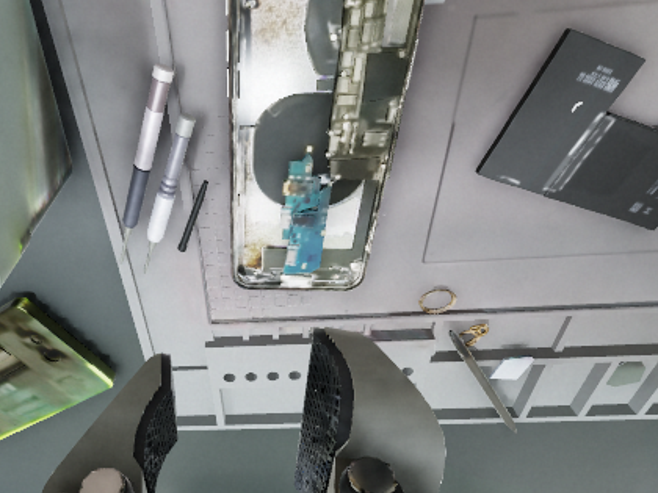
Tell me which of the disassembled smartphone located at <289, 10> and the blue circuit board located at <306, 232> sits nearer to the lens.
The disassembled smartphone

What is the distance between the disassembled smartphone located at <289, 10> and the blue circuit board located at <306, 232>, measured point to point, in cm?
8.9 centimeters

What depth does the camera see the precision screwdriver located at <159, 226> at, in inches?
8.1 inches

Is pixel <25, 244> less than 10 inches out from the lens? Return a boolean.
True

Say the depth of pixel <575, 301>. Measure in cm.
27.9 centimeters

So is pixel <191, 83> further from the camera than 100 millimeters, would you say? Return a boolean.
True

